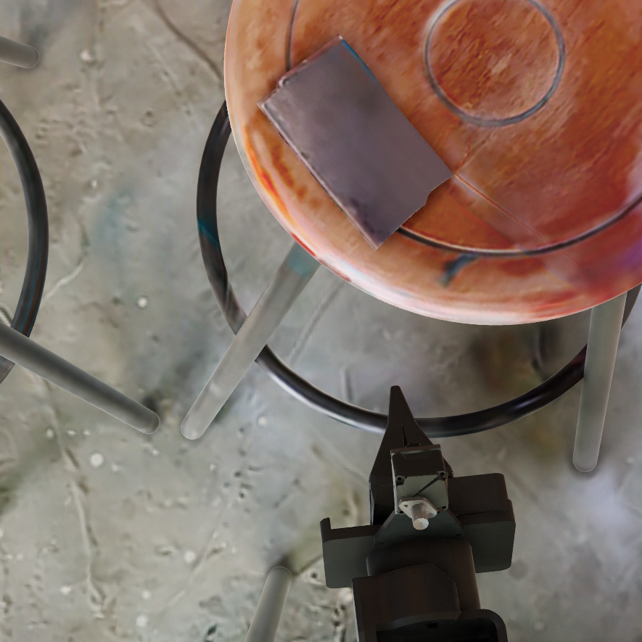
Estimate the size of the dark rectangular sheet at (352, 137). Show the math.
Real size ≈ 11.8 cm
Opposite edges: (295, 66), (414, 213)
Size in pixels = √((414 - 295)² + (213 - 66)²) = 189 px
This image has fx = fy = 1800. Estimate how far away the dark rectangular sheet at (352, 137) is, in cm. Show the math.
Distance = focal length × real size / size in pixels = 1800 × 11.8 / 189 = 112.4 cm
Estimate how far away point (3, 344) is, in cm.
145.3
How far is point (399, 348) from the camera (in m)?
1.855
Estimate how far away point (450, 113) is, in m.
1.112
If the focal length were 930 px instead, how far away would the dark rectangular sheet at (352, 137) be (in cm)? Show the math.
Distance = focal length × real size / size in pixels = 930 × 11.8 / 189 = 58.1 cm
